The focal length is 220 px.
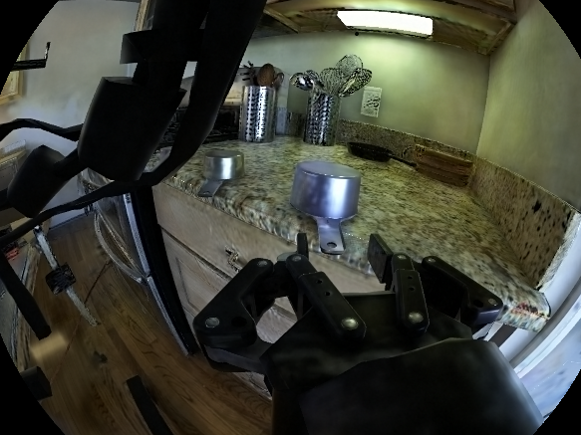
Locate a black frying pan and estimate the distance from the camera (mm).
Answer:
[389,154], 567 mm

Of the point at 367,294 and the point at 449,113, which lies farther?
the point at 449,113

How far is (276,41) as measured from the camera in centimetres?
78.8

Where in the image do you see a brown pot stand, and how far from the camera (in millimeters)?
(458, 168), 469 millimeters

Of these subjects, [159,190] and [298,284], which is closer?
[298,284]

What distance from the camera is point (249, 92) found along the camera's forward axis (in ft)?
1.902

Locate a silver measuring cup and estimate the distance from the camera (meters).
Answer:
[319,181], 0.224 meters

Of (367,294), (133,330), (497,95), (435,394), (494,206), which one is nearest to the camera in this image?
(435,394)

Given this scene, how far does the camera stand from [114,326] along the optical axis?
0.857 meters

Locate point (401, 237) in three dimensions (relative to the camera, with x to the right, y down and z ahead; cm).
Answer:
(12.0, 2.2, 21.9)

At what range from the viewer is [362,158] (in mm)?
603

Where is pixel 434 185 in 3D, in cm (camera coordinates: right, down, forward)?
(34.2, -7.6, 44.9)

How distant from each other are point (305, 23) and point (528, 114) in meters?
0.836

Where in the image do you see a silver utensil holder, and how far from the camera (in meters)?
(269, 131), 0.653 meters

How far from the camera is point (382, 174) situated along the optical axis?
0.461 metres

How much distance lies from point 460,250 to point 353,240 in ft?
0.448

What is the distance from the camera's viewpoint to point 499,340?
16.5cm

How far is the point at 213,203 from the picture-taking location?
30.3cm

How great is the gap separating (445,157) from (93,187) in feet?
3.130

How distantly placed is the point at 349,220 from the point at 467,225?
0.684 ft

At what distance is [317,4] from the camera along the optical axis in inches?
18.69

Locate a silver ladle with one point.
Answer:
(305, 80)
